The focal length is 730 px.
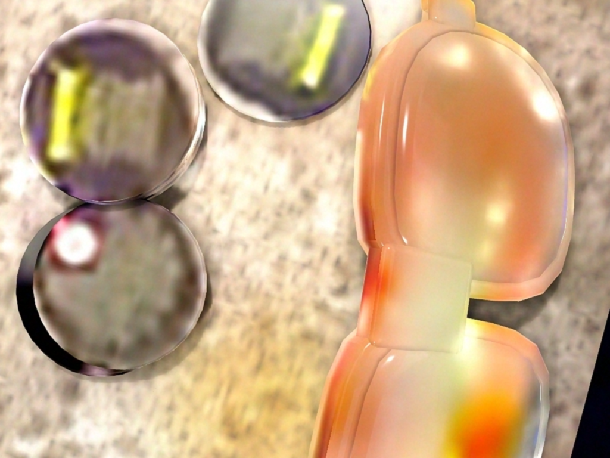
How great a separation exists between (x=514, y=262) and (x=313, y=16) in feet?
0.23

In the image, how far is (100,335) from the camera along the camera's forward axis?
160 mm

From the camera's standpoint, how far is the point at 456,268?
0.14 m

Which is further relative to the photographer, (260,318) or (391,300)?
(260,318)

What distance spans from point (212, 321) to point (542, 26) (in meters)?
0.10

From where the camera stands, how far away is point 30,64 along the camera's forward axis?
0.17 metres

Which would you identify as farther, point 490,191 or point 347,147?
point 347,147

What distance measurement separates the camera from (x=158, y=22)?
17.1 centimetres

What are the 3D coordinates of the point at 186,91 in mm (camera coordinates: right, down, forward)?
(-26, -30, 160)

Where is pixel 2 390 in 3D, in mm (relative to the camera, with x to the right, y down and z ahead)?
(-69, 37, 167)

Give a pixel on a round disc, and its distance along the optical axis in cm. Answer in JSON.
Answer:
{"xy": [80, 123], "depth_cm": 16.1}

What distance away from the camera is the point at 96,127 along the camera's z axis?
16.1 centimetres

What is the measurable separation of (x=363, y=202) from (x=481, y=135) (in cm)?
2.8

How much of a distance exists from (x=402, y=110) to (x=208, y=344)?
0.220 feet

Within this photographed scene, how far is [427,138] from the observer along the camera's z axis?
13.9 cm

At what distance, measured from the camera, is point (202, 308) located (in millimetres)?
160

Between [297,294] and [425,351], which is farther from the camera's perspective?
[297,294]

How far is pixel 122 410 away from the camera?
6.44 inches
